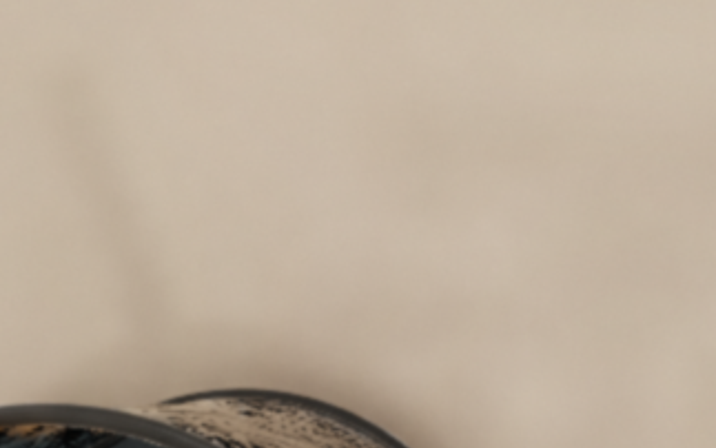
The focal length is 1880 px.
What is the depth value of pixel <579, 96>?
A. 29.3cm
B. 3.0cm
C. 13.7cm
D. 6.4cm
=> A. 29.3cm
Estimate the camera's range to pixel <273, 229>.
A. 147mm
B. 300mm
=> B. 300mm
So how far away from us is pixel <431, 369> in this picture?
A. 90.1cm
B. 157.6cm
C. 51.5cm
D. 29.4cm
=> D. 29.4cm
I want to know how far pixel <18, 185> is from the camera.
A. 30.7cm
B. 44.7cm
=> A. 30.7cm
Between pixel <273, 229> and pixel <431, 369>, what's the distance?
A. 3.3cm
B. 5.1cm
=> A. 3.3cm
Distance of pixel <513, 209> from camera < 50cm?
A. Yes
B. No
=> A. Yes
